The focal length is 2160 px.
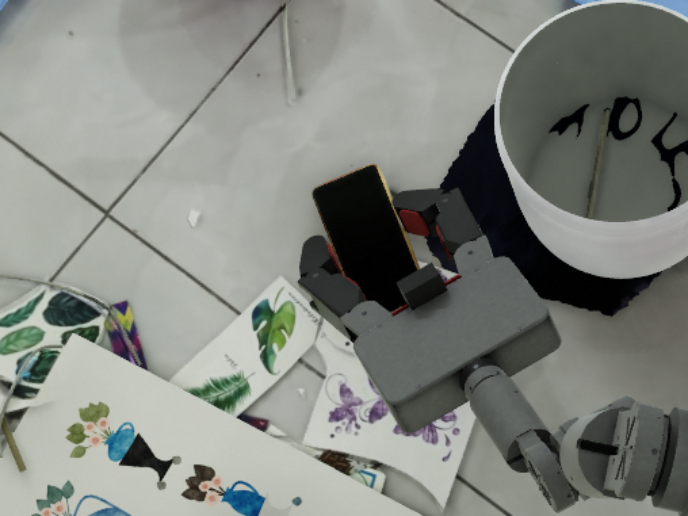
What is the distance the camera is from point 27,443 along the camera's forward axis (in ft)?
7.514

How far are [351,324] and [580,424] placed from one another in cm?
41.1

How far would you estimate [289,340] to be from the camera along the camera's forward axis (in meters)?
2.288

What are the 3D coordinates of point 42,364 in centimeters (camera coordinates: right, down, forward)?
(-31.8, 11.3, 231.5)

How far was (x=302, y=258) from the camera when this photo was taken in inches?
88.10

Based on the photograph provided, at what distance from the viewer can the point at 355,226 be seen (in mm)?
2278

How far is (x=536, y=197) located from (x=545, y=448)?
0.289 metres

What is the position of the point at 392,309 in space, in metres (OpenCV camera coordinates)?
(0.050, 0.053, 2.241)

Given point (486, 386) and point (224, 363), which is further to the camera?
point (224, 363)

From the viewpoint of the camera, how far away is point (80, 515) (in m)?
2.258

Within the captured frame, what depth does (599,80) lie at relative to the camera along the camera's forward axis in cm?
228.8

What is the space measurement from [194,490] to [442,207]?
15.29 inches

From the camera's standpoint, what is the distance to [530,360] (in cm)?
205.1

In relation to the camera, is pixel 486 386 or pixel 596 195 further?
pixel 596 195

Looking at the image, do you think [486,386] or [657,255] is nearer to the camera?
[486,386]

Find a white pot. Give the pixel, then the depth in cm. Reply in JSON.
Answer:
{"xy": [664, 76], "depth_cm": 225.7}

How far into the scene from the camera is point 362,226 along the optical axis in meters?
2.277

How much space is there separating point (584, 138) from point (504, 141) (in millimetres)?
176
